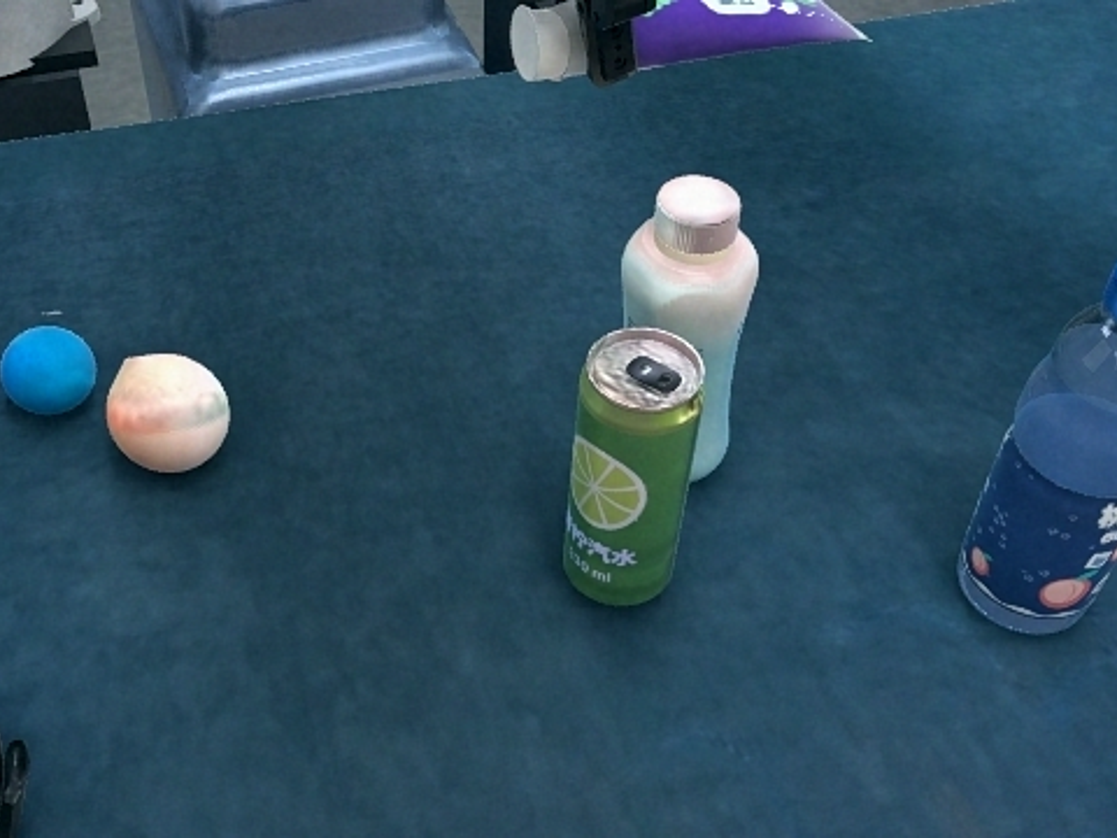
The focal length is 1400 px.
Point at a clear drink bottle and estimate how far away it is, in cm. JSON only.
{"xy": [1027, 520], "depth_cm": 64.5}
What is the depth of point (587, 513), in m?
0.660
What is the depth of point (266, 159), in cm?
96.5
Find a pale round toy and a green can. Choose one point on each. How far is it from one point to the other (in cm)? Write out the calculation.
Pale round toy: pixel (178, 399), depth ≈ 71.9 cm
Green can: pixel (645, 436), depth ≈ 60.9 cm
Gap in the image plane ≈ 23.0 cm
Depth gap = 71.9 − 60.9 = 11.0 cm
Straight-line distance = √(gap in the image plane² + depth gap²) = √(23.0² + 11.0²) = 25.5 cm
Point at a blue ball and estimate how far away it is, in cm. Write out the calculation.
Position in the image: (61, 378)
Edge pixels: (0, 370), (94, 370)
Size in pixels = 94 − 0 = 94 px
True size ≈ 4.9 cm
Depth = focal length × true size / size in pixels = 1400 × 4.9 / 94 = 73.0 cm
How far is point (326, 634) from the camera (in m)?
0.688
